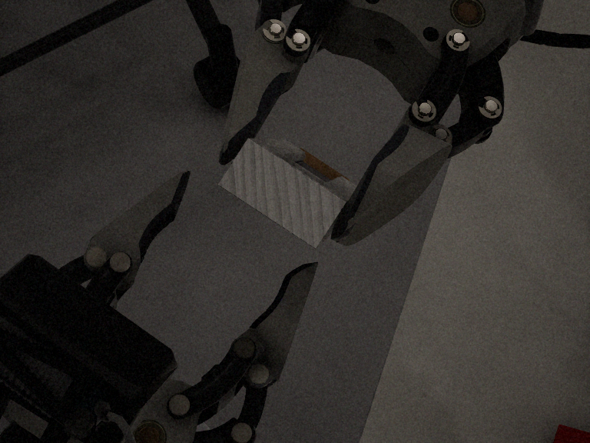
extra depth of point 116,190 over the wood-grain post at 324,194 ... 1.3 metres
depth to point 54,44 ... 2.0 metres
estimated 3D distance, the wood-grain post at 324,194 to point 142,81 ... 1.4 metres
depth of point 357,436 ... 1.8 metres
